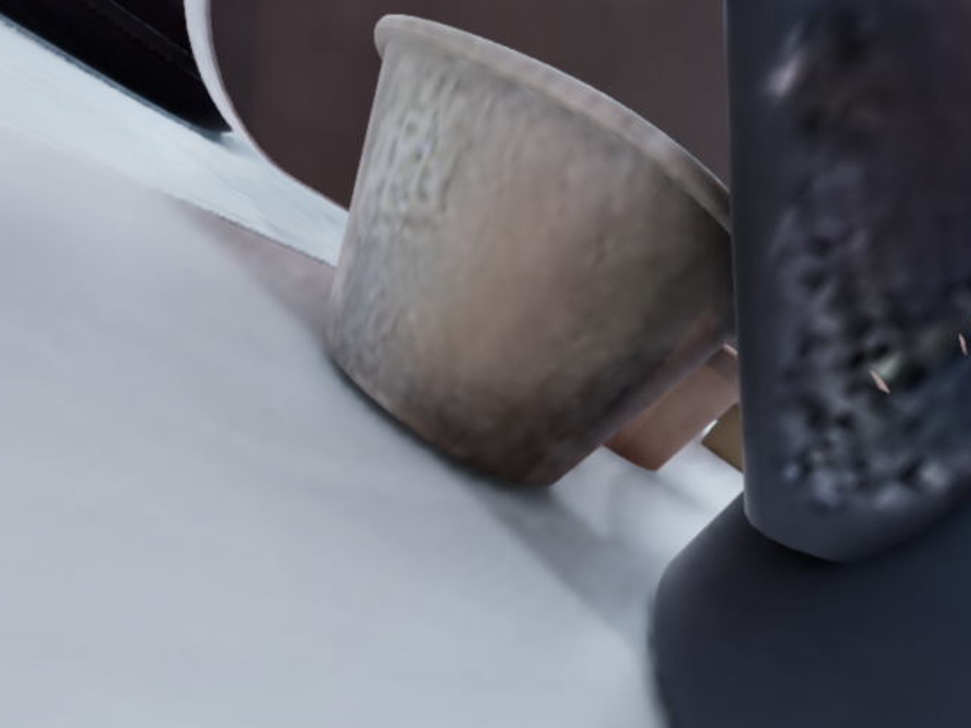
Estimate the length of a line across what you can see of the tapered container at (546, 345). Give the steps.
Real span ≈ 6.5 cm
Opposite edges: (352, 198), (714, 353)
Apparent span = √((714 - 352)² + (353 - 198)²) = 394 px
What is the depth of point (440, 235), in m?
0.07
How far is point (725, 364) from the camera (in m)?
0.15
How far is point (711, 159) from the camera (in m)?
0.26
